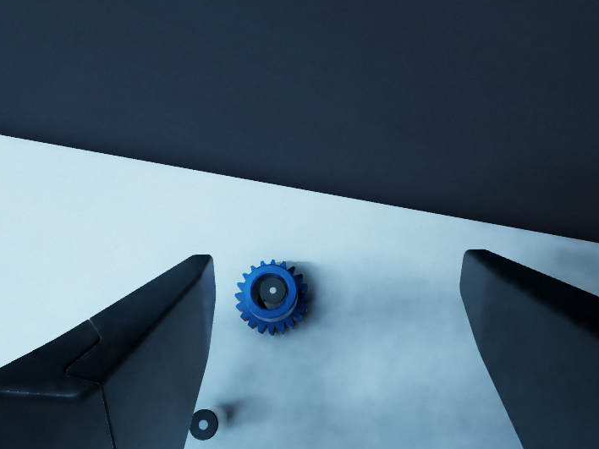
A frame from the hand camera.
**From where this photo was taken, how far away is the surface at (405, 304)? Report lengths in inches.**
About 6.4 in

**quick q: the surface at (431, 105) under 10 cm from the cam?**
No

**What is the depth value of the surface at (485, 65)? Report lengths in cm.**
About 19.4 cm

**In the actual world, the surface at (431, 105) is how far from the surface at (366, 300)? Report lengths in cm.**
About 7.9 cm

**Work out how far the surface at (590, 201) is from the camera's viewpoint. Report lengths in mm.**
About 179 mm

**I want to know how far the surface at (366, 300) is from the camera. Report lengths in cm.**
About 16.2 cm

